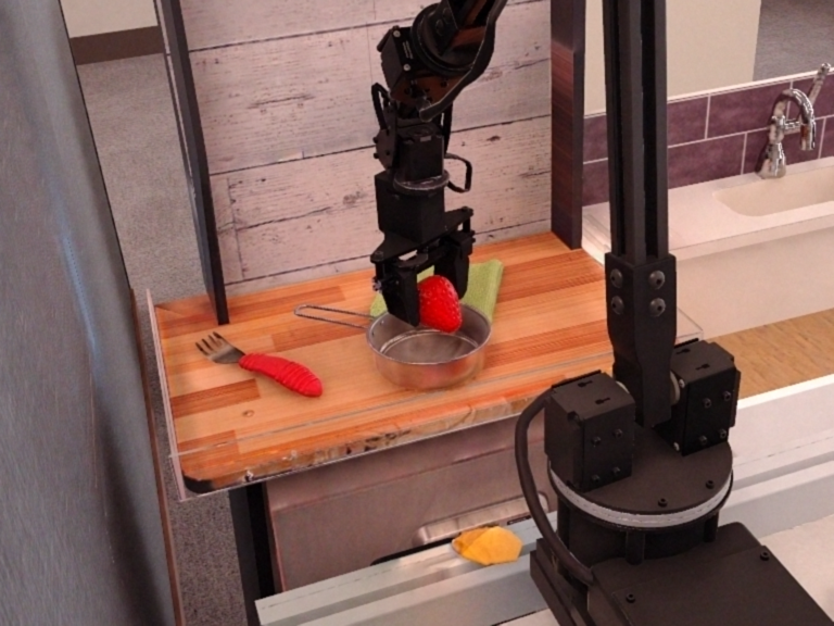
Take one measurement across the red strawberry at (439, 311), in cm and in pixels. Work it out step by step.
Actual size ≈ 4.3 cm
Opposite edges: (437, 275), (441, 331)
Apparent size = √((441 - 437)² + (331 - 275)²) = 56 px
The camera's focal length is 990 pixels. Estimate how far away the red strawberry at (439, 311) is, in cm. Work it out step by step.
Distance = focal length × actual size / apparent size = 990 × 4.3 / 56 = 76.0 cm
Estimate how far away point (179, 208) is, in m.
2.432
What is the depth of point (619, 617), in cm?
47.5
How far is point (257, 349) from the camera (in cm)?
81.7
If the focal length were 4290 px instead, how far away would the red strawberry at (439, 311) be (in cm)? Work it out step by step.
Distance = focal length × actual size / apparent size = 4290 × 4.3 / 56 = 329.4 cm
